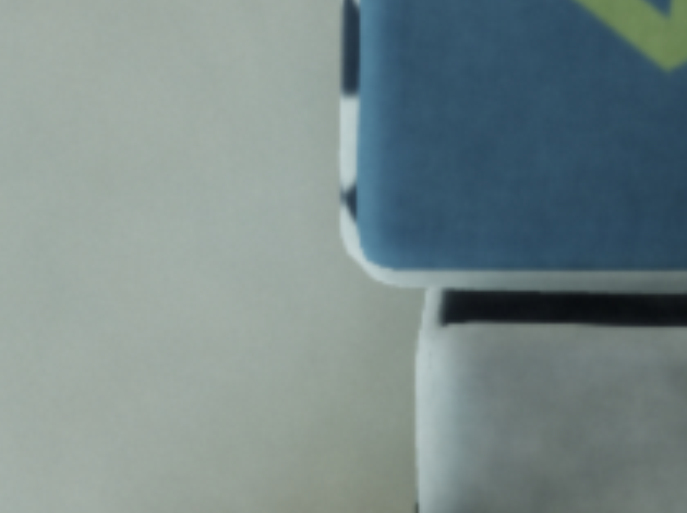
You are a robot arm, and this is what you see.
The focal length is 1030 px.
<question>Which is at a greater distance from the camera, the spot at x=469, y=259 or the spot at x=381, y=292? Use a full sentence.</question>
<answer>For the spot at x=469, y=259 versus the spot at x=381, y=292, the deeper object is the spot at x=381, y=292.</answer>
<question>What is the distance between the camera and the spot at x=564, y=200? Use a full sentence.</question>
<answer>In camera coordinates, the spot at x=564, y=200 has a depth of 11.9 cm.</answer>
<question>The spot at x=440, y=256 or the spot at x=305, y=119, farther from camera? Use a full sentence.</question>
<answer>From the camera's viewpoint, the farther of the spot at x=440, y=256 and the spot at x=305, y=119 is the spot at x=305, y=119.</answer>
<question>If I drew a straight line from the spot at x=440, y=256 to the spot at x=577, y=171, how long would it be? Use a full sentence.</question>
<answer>distance from the spot at x=440, y=256 to the spot at x=577, y=171 is roughly 1.9 cm</answer>
